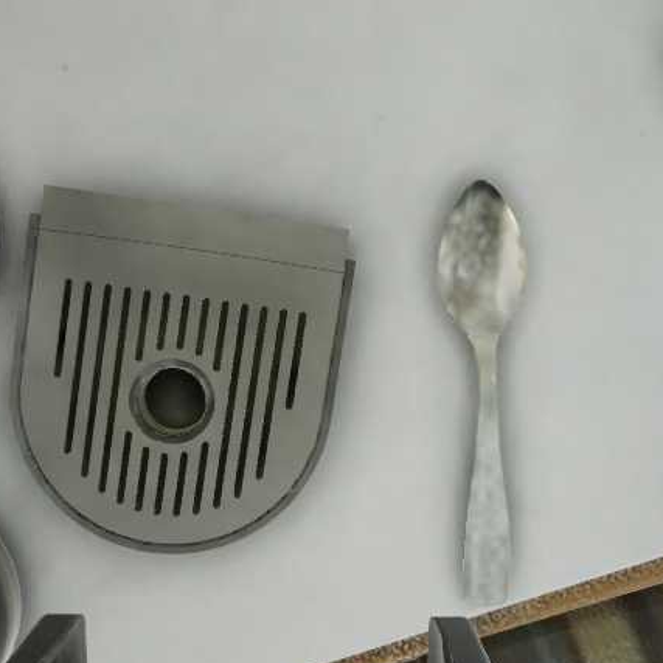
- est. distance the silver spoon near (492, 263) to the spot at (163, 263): 0.115 m
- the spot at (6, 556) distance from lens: 0.288 m
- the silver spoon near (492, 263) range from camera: 0.296 m
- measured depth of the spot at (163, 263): 0.267 m
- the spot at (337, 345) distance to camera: 0.270 m
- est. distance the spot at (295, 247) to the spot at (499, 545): 0.131 m
